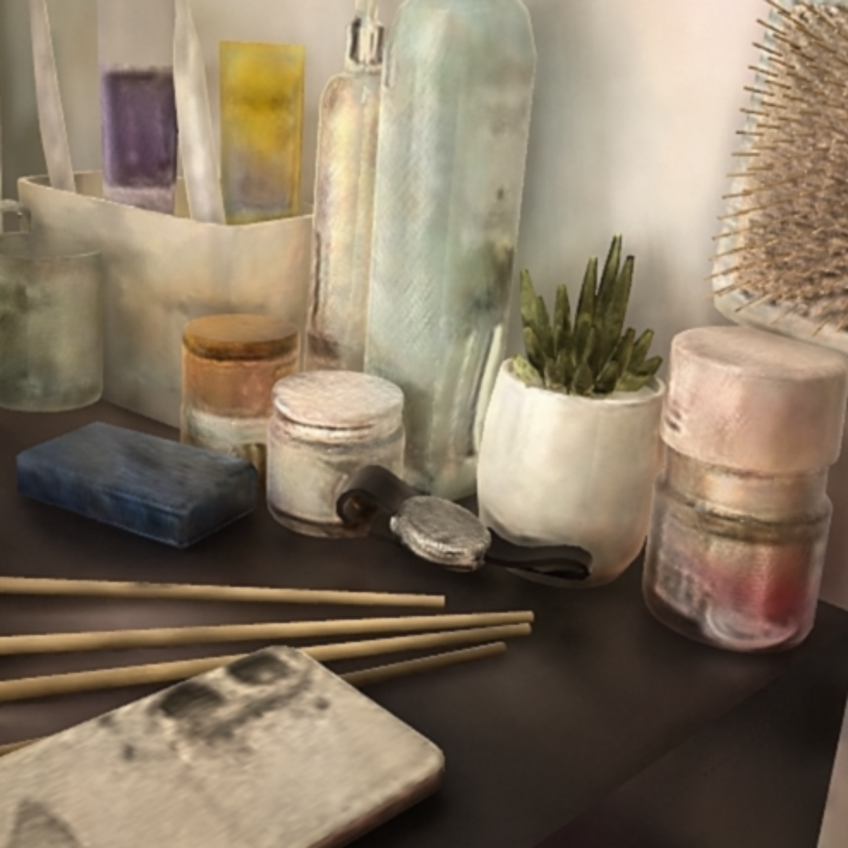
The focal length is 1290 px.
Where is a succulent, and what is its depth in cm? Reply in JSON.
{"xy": [589, 383], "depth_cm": 46.5}
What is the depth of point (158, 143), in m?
0.661
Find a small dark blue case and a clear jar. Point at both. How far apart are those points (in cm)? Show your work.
Small dark blue case: pixel (93, 469), depth: about 52.4 cm
Clear jar: pixel (745, 539), depth: about 44.4 cm
Gap in the image plane: about 24.2 cm
Depth gap = 52.4 - 44.4 = 8.0 cm
Straight-line distance = sqrt(gap in the image plane^2 + depth gap^2) = sqrt(24.2^2 + 8.0^2) = 25.5 cm
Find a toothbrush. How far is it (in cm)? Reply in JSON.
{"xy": [206, 187], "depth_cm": 59.4}
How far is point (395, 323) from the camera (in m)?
0.547
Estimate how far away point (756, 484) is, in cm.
44.1
